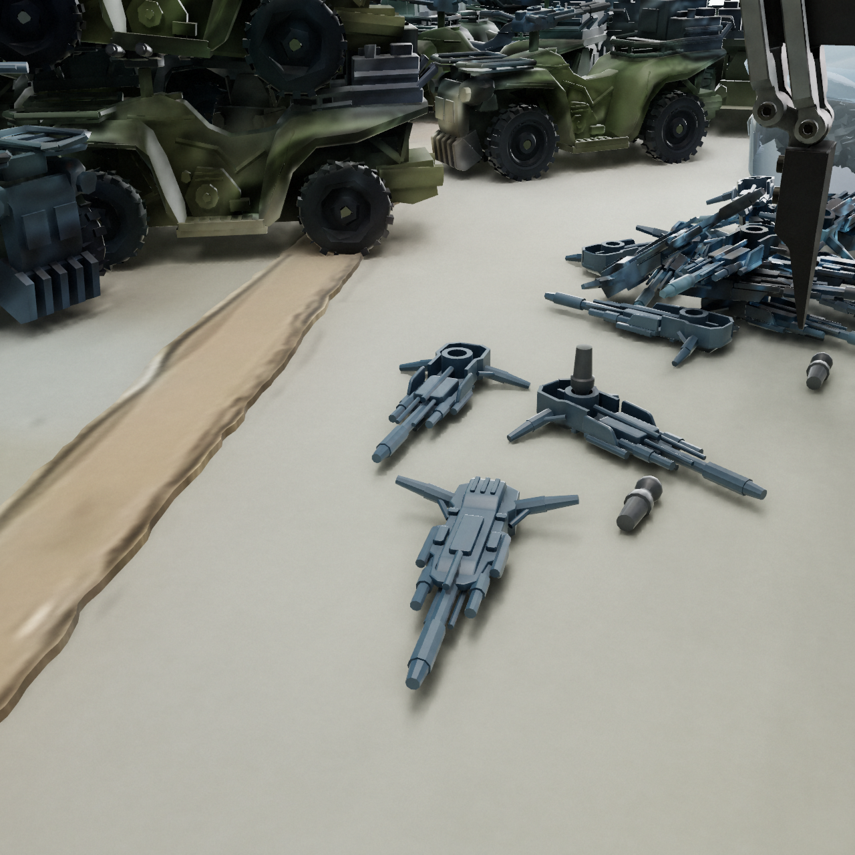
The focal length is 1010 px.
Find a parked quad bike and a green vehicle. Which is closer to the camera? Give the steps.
Parked quad bike: pixel (67, 258), depth ≈ 39.8 cm
Green vehicle: pixel (668, 111), depth ≈ 64.8 cm
Comparison: 39.8 < 64.8
Closer: parked quad bike
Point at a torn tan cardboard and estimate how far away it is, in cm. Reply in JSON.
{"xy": [59, 548], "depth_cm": 24.9}
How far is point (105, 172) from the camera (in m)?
0.46
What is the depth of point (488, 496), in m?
0.25
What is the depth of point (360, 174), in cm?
46.1
